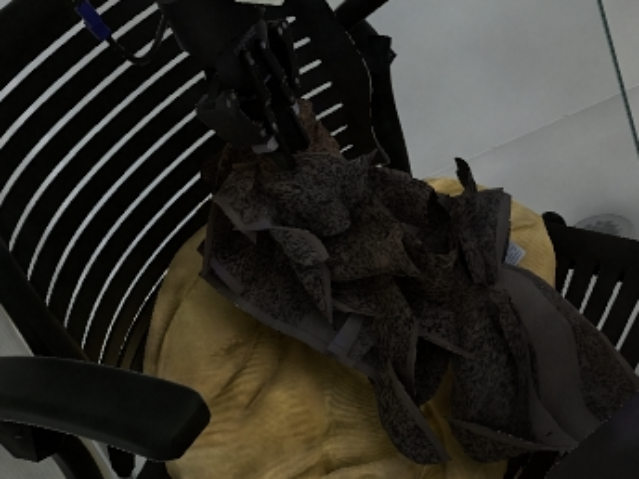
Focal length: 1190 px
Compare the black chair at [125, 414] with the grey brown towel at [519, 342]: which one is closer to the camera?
the black chair
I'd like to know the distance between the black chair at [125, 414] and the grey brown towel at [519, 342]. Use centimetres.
31.1 centimetres
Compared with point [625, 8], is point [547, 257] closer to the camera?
yep
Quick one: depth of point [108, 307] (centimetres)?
101.2 centimetres
